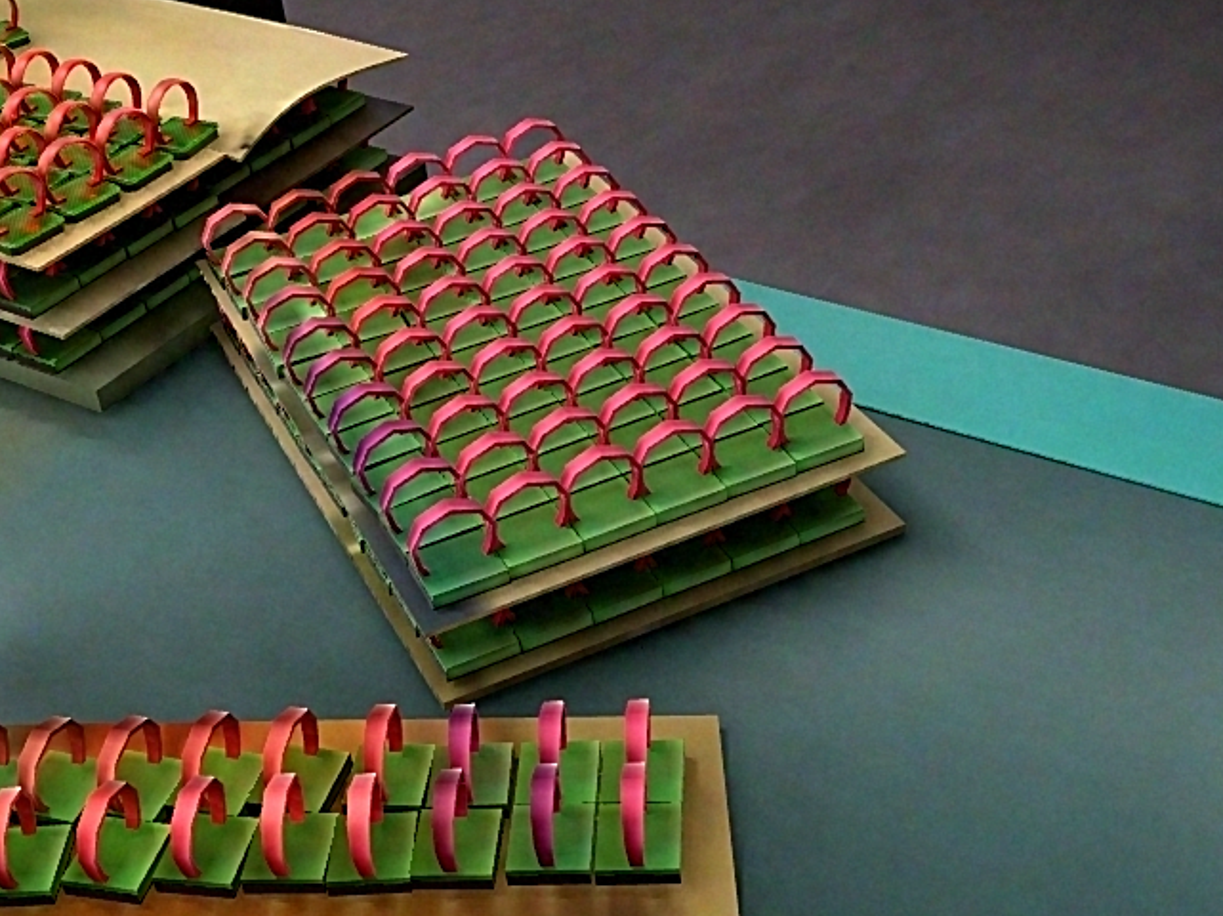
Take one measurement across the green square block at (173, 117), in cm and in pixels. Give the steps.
Real size: about 5.3 cm
Endpoints: (153, 87), (196, 152)
Size in the image = sqrt((196 - 153)^2 + (152 - 87)^2) = 78 px
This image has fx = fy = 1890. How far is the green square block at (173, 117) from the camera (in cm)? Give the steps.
Distance = focal length * real size / size in the image = 1890 * 5.3 / 78 = 128.4 cm
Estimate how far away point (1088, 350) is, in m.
2.609
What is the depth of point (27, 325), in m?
1.279
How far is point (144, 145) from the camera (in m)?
1.348
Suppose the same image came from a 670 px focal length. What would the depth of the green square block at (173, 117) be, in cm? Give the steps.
Distance = focal length * real size / size in the image = 670 * 5.3 / 78 = 45.5 cm
